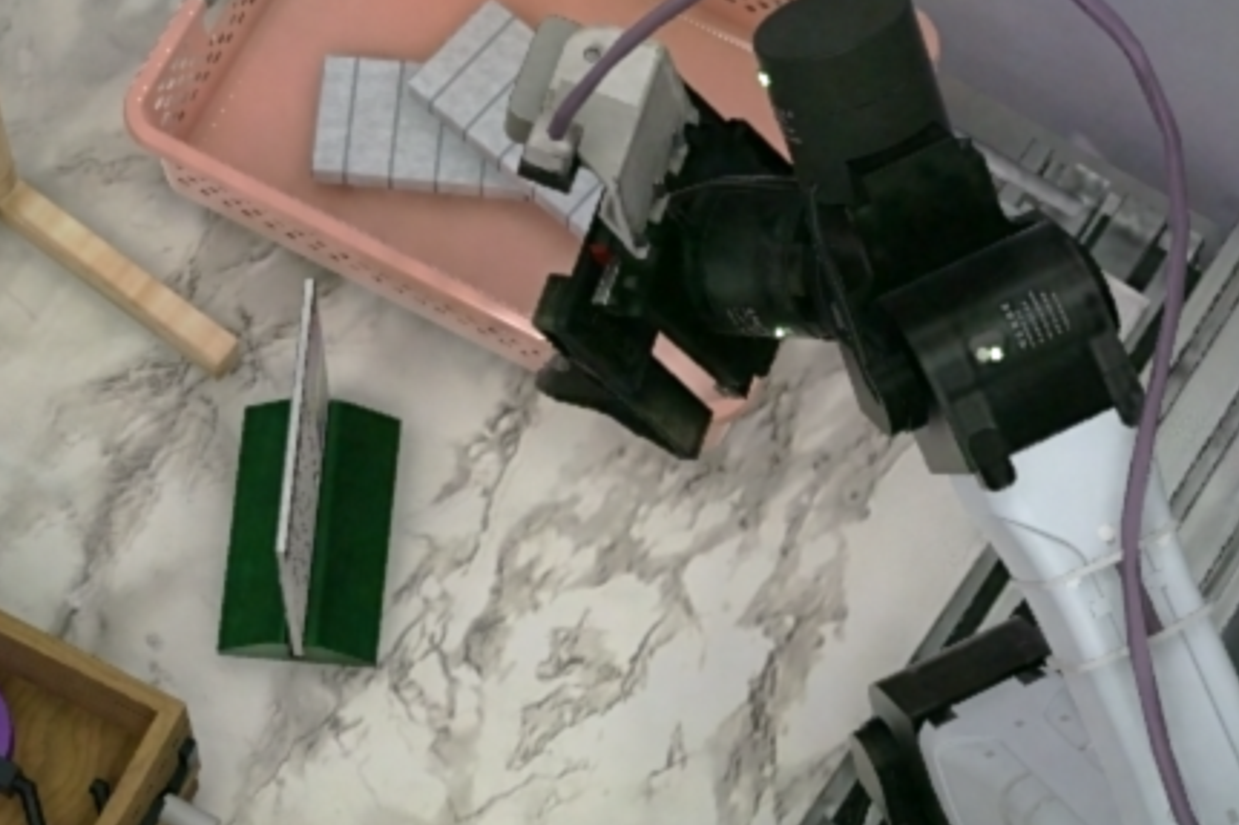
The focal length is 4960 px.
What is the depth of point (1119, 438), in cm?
164.2
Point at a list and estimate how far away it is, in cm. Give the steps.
Pixel: (297, 455)
Edge pixels: (287, 614), (319, 317)
Apparent span = sqrt((319 - 287)^2 + (614 - 317)^2) = 299 px
Real span: about 12.2 cm
Depth = focal length * real span / apparent span = 4960 * 12.2 / 299 = 202.4 cm
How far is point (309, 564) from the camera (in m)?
2.093
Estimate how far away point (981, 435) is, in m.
1.631
